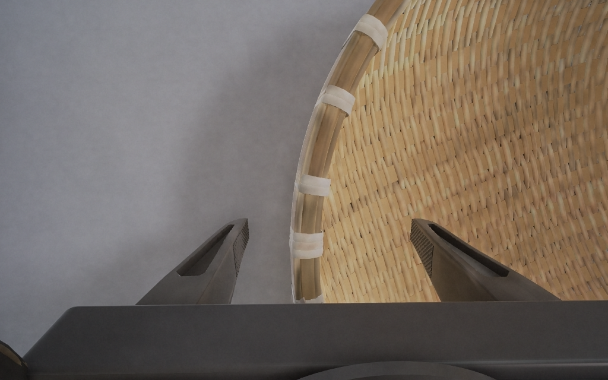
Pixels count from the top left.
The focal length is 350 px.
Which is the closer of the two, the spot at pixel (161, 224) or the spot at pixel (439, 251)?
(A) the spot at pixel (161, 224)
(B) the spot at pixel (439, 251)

(B) the spot at pixel (439, 251)

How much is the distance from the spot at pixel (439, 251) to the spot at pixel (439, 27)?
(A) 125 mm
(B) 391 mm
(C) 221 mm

(A) 125 mm

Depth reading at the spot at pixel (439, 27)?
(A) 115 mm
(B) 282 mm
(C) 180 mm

(C) 180 mm

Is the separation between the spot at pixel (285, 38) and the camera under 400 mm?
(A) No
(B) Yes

(B) Yes

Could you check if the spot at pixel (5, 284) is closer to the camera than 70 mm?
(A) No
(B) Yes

(A) No

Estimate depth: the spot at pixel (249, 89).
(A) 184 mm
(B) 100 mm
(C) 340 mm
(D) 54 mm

(A) 184 mm

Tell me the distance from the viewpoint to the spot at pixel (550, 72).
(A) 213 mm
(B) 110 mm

(A) 213 mm

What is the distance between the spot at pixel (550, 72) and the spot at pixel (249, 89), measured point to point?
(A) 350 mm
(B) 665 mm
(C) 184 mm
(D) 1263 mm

(C) 184 mm

